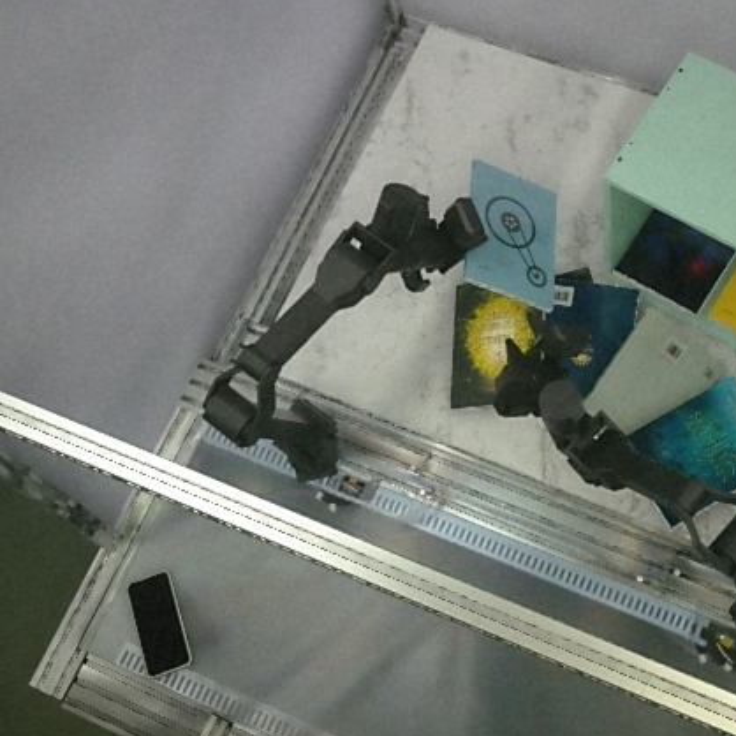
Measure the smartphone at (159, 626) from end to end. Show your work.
Actual size ≈ 15.6 cm
Edge pixels: (147, 575), (171, 674)
Size in pixels = √((171 - 147)² + (674 - 575)²) = 102 px
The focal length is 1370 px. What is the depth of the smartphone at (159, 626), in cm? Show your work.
Depth = focal length · actual size / size in pixels = 1370 · 15.6 / 102 = 209.5 cm
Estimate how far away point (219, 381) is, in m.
1.803
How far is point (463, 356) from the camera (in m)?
2.179
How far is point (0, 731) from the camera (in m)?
2.818
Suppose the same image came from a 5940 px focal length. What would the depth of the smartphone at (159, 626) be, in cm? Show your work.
Depth = focal length · actual size / size in pixels = 5940 · 15.6 / 102 = 908.5 cm
